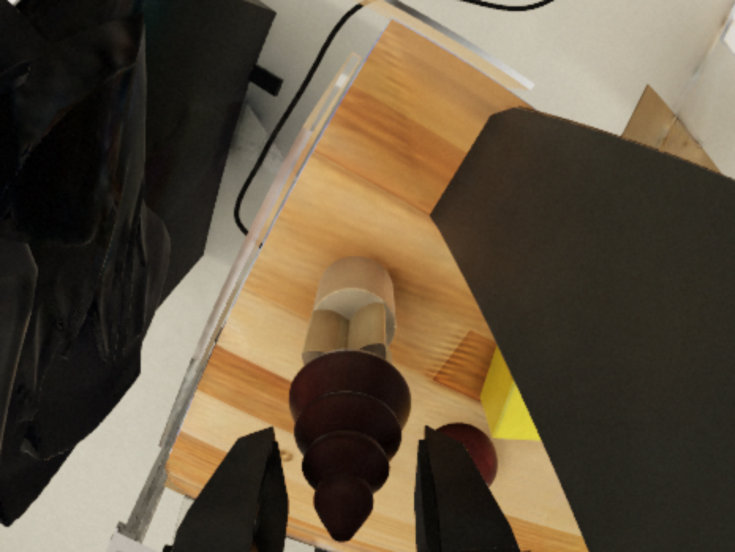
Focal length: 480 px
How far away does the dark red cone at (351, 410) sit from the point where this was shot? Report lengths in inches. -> 4.3
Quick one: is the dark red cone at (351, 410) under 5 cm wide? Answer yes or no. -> Yes
